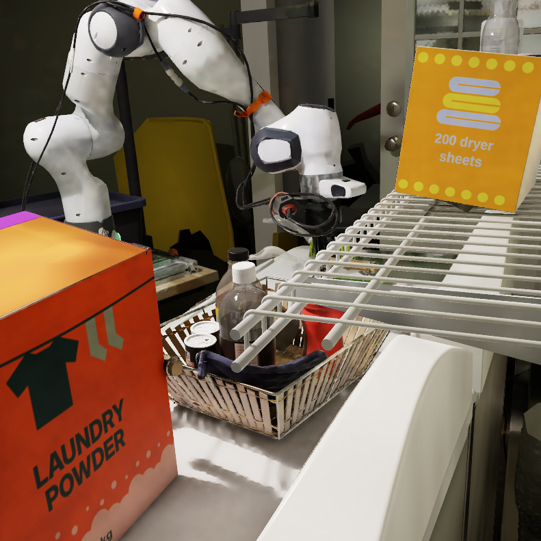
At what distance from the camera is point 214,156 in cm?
316.6

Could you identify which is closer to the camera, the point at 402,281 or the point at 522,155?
the point at 402,281

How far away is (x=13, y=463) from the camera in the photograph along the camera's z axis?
49.0cm

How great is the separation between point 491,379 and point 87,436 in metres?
0.795

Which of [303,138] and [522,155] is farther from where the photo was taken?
[303,138]

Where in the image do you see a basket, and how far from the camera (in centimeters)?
(351, 367), 87.1 centimeters

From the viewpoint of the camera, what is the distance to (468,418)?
82.5 cm

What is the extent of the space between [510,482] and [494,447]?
0.778 m

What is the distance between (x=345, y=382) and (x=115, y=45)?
2.675 ft

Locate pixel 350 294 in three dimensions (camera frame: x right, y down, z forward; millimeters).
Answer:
(52, 16, 412)

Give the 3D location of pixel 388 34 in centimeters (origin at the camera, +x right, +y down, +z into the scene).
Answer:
(47.0, -93.5, 256.1)

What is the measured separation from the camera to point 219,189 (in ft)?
10.383

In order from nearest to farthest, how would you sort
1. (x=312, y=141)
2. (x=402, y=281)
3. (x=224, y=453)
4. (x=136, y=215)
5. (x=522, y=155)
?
1. (x=402, y=281)
2. (x=522, y=155)
3. (x=224, y=453)
4. (x=312, y=141)
5. (x=136, y=215)

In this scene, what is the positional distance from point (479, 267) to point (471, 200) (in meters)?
0.594

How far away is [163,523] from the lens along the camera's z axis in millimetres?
646

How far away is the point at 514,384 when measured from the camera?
2676 mm

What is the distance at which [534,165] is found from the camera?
0.607 meters

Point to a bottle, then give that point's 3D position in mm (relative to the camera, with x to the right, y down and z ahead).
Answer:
(503,5), at (340, -385, 938)

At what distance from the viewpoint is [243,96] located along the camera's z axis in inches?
53.01
